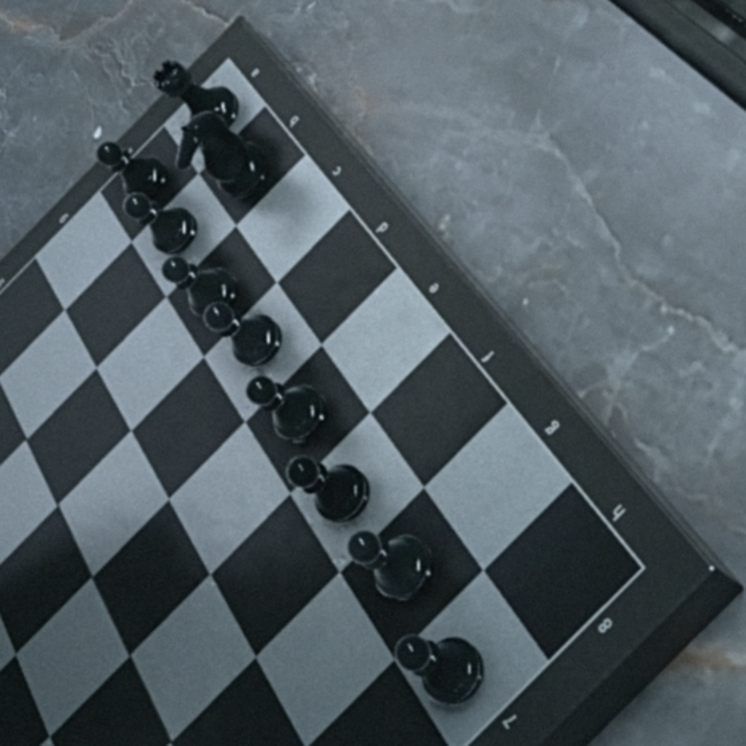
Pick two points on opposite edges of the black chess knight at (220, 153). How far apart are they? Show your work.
Actual size ≈ 3.1 cm
Endpoints: (182, 133), (266, 177)
Size in the image = √((266 - 182)² + (177 - 133)²) = 95 px
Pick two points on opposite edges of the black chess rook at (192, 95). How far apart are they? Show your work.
Actual size ≈ 3.1 cm
Endpoints: (152, 74), (235, 118)
Size in the image = √((235 - 152)² + (118 - 74)²) = 94 px
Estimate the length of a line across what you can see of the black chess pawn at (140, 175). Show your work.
Actual size ≈ 2.3 cm
Endpoints: (99, 161), (164, 184)
Size in the image = √((164 - 99)² + (184 - 161)²) = 69 px
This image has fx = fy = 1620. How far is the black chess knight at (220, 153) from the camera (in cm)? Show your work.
Distance = focal length × actual size / size in the image = 1620 × 3.1 / 95 = 52.9 cm
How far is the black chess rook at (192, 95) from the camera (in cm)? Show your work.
Distance = focal length × actual size / size in the image = 1620 × 3.1 / 94 = 53.4 cm
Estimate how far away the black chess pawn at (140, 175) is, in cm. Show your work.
Distance = focal length × actual size / size in the image = 1620 × 2.3 / 69 = 54.0 cm
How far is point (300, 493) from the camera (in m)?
0.448
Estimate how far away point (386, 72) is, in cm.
53.7
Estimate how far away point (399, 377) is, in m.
0.449
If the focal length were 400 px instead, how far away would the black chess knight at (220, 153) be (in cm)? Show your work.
Distance = focal length × actual size / size in the image = 400 × 3.1 / 95 = 13.1 cm
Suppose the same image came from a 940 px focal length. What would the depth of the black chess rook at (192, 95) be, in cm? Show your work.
Distance = focal length × actual size / size in the image = 940 × 3.1 / 94 = 31.0 cm
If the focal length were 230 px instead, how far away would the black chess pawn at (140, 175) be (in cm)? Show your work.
Distance = focal length × actual size / size in the image = 230 × 2.3 / 69 = 7.7 cm
